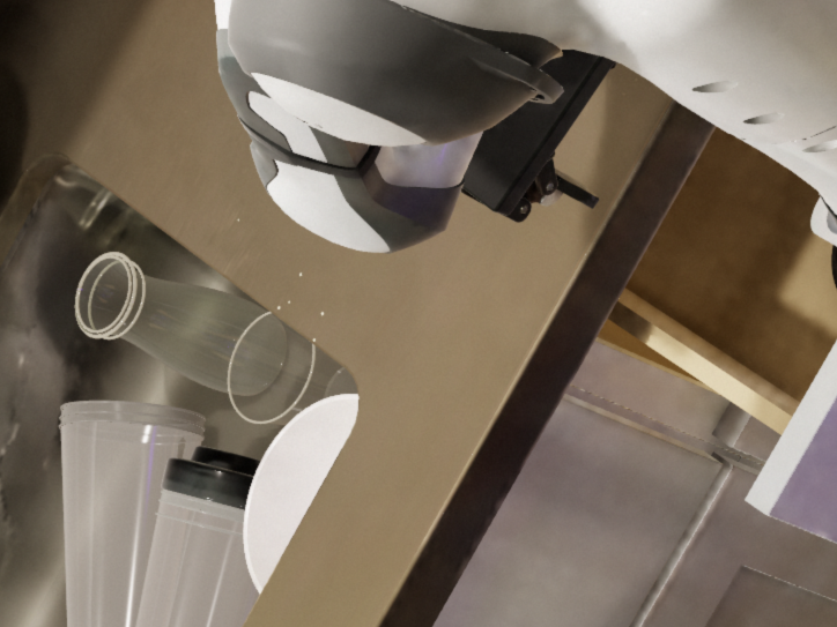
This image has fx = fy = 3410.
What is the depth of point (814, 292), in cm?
203.8
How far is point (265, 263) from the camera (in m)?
2.116
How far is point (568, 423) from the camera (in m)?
2.000
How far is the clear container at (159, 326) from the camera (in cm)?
231.7
